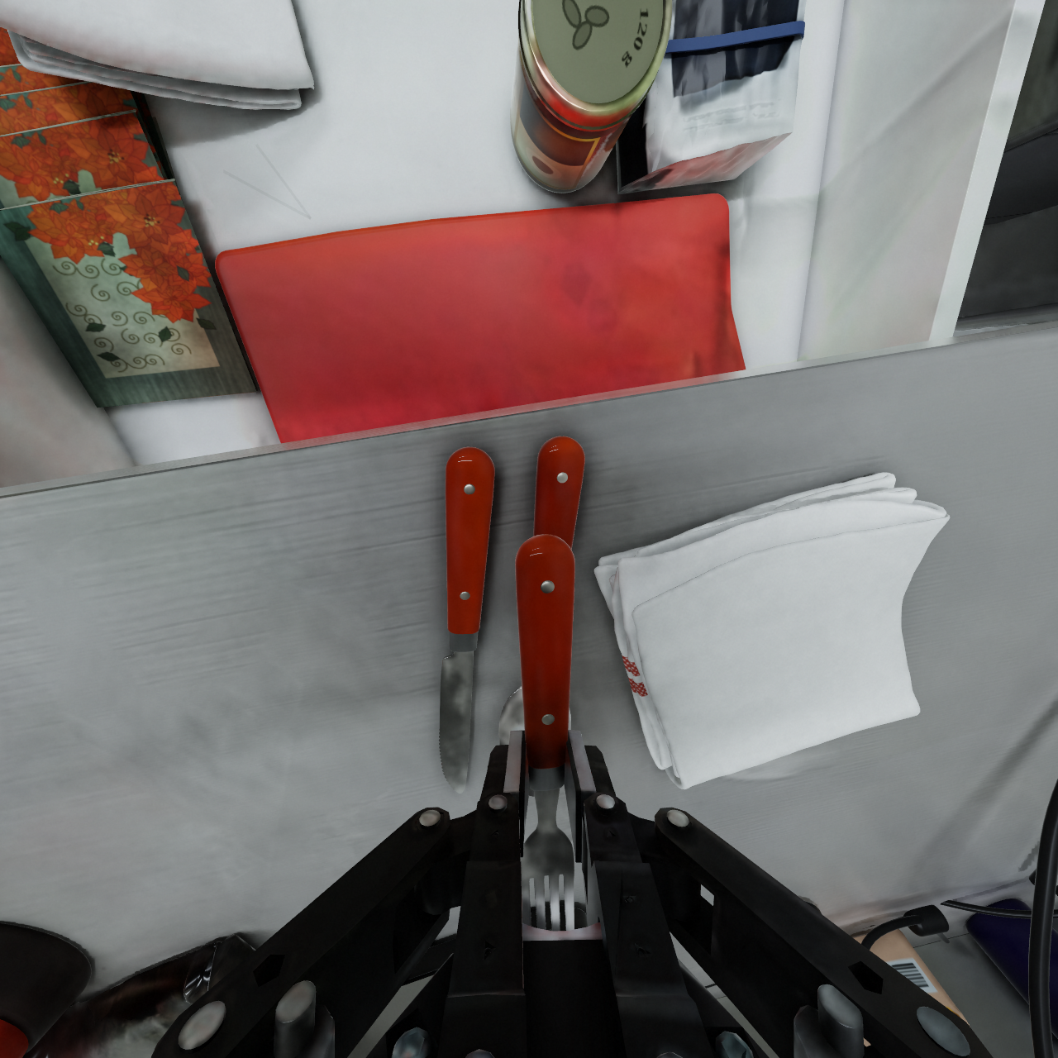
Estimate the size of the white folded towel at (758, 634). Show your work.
Real span ≈ 14.0 cm
Endpoints: (628, 677), (907, 587)
Span in the image = √((907 − 628)² + (677 − 587)²) = 293 px
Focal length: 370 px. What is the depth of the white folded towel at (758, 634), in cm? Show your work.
Depth = focal length × real span ÷ span in the image = 370 × 14.0 ÷ 293 = 17.7 cm
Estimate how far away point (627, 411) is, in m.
0.156
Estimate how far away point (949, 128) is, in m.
0.210
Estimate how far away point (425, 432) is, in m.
0.150
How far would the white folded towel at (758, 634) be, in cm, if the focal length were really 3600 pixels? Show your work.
Depth = focal length × real span ÷ span in the image = 3600 × 14.0 ÷ 293 = 172.0 cm
